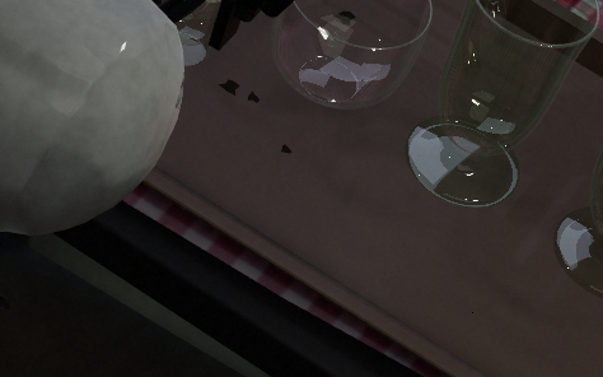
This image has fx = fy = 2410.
Q1. Give the 3D distance separating the surface at <582, 116> and the surface at <311, 275>. (Unit: cm) Just the number.
A1. 25

Q2. Give the 3D distance separating the surface at <17, 353> and the surface at <332, 240>. (Unit: cm) Just the number.
A2. 85

Q3. Give the 3D distance separating the surface at <224, 299> and the surface at <51, 322>. (Unit: cm) Just the number.
A3. 88

Q4. Camera-to-surface at <51, 322> range? (Unit: cm) Just the number.
A4. 217

Q5. Which of the surface at <582, 116> or the surface at <17, 353> is the shorter distance from the camera?
A5. surface at <582, 116>

